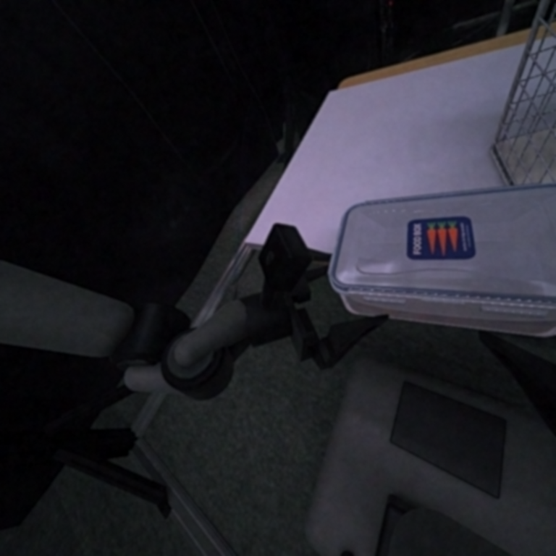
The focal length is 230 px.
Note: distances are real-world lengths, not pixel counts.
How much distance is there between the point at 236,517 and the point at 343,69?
2334 mm

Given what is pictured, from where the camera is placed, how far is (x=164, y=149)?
1159 millimetres

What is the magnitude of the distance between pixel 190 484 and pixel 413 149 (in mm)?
1246

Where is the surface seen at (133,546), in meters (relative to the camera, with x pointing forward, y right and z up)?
(0.856, -0.530, -0.987)

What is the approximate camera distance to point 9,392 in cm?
92.6

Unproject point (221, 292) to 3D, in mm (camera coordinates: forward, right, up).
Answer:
(1264, -304, -80)

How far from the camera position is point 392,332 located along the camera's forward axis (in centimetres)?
84.9

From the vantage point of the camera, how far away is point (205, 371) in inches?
7.87

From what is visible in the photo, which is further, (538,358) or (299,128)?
(299,128)

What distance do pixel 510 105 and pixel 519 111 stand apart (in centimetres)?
12.3

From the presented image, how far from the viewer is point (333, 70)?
1434mm

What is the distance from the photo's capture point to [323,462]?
60.9cm

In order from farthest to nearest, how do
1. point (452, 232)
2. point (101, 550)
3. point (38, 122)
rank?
point (101, 550) → point (38, 122) → point (452, 232)

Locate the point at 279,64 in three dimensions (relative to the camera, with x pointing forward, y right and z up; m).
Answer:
(1.255, 0.010, 1.151)

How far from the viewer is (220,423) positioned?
3.098ft

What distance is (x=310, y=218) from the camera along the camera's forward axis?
1.410ft

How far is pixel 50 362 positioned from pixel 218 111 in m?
1.487

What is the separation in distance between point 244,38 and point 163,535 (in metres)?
2.395

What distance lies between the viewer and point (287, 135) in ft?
4.659

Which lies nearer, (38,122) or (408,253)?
(408,253)

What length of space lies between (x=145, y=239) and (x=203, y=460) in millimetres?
1002

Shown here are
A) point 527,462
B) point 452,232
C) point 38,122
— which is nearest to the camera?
point 452,232

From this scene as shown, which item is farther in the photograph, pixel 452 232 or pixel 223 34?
pixel 223 34
